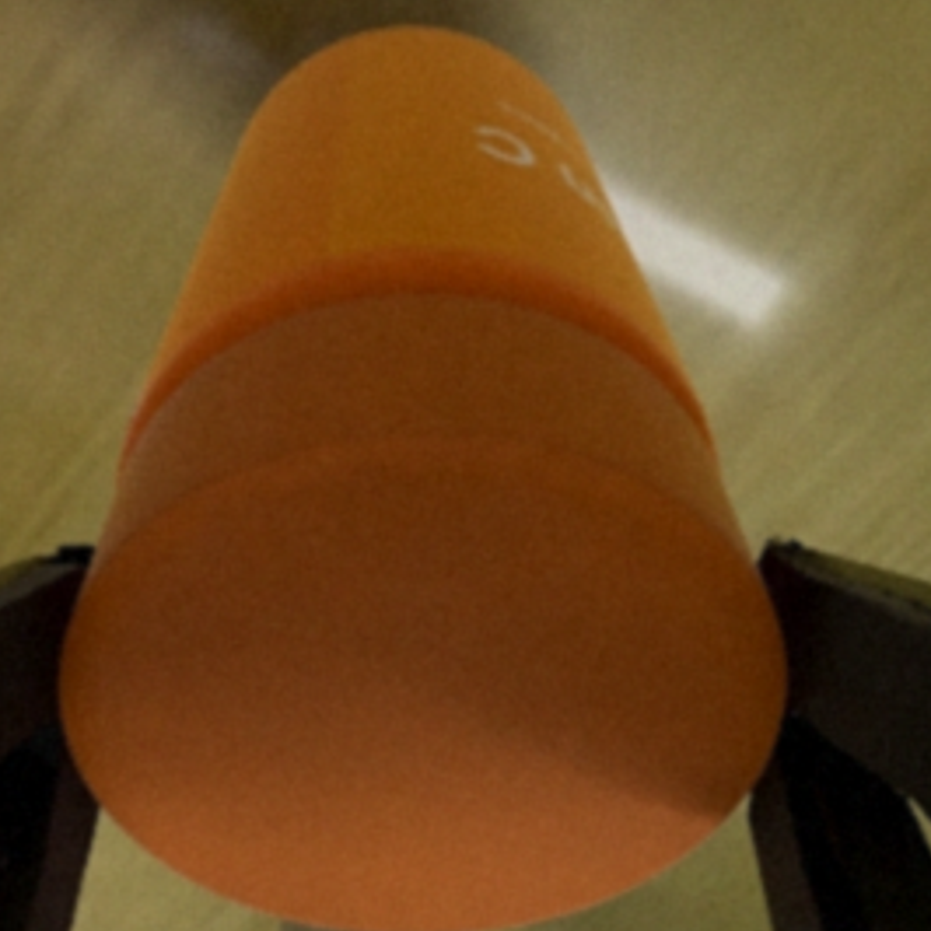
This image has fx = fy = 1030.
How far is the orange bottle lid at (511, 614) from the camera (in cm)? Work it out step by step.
True size ≈ 4.3 cm
Opposite edges: (73, 614), (777, 614)
Apparent size = 777 − 73 = 704 px
Depth = focal length × true size / apparent size = 1030 × 4.3 / 704 = 6.3 cm
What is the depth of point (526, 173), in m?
0.093
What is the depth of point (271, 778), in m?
0.072
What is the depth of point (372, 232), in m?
0.077
